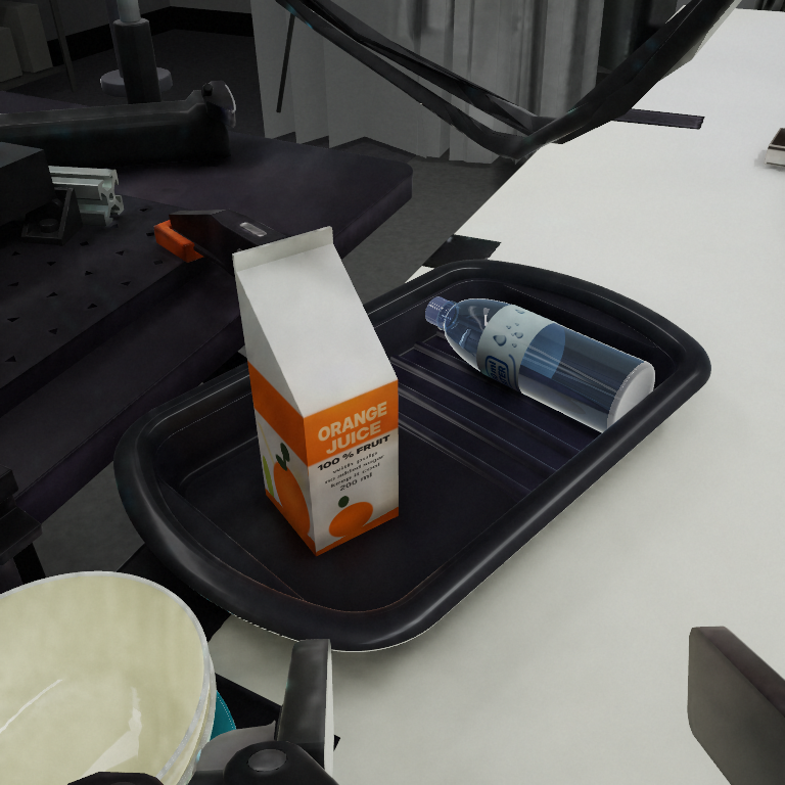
- How far do I need to slide sideways to line up with the water bottle in mm? Format: JSON Use signs: + is right.
- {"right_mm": 61}
- Which vertical adjustment, up or down in the camera picture, aims the jaws straight at the toy juice carton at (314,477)? Format: JSON
- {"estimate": "up"}
- Find the offset of the point at (376,767) from the fingertip point, expressed in the gripper frame. (in mm) Format: JSON Positive means right and down and forward.
- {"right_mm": -24, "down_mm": 64, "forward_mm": 67}
- left or right of the gripper, the toy juice carton? Format: JSON
- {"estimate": "left"}
- Under 920 mm from my fingertips to the point at (284,208)? Format: JSON
- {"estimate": true}
- which way to nudge the arm for the point at (731,606), left or right
Format: JSON
- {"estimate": "right"}
- Would the hand remain short of the water bottle following a 100 mm forward move along its axis? Format: JSON
- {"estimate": true}
